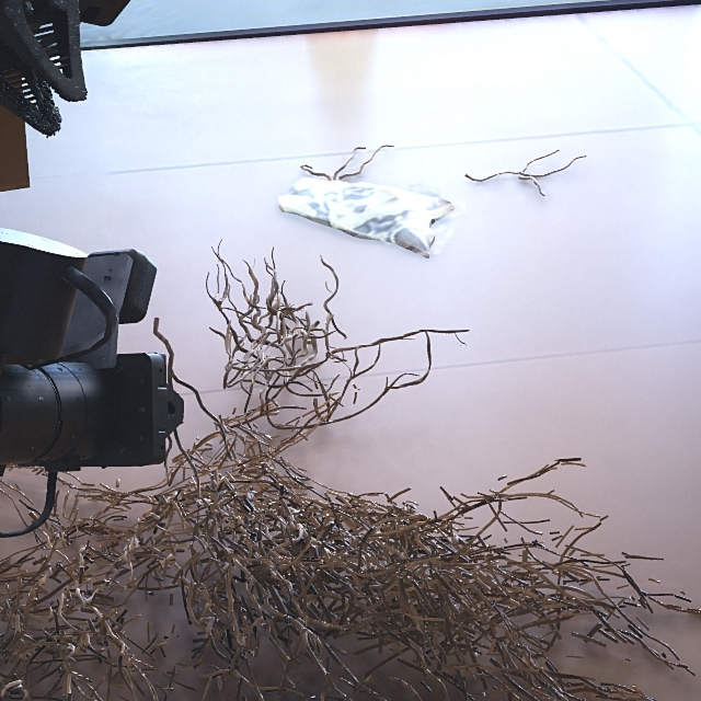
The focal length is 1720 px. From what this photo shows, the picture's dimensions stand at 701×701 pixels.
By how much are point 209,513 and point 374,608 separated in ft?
0.538

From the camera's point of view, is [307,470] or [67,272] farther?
[307,470]

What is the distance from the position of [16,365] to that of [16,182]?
1.568 feet

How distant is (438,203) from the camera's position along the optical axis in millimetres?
1992

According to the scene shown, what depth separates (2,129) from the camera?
1.402m

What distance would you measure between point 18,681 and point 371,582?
0.255m

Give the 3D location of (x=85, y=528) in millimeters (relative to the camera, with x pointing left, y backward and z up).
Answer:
(212, -1375, -143)

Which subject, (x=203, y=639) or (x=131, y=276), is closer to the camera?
(x=131, y=276)

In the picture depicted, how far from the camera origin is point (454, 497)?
124.4cm

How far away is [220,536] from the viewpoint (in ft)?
4.212

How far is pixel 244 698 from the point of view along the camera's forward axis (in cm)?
116.0

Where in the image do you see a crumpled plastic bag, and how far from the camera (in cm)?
(318, 200), 199.8 cm

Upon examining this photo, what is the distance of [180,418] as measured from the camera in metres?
1.090

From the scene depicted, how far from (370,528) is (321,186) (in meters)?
0.875

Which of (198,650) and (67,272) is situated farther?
(198,650)

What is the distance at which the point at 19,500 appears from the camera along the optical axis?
142.7 centimetres

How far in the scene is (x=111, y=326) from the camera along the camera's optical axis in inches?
36.59

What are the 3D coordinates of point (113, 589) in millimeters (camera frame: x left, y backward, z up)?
(179, -1293, -180)
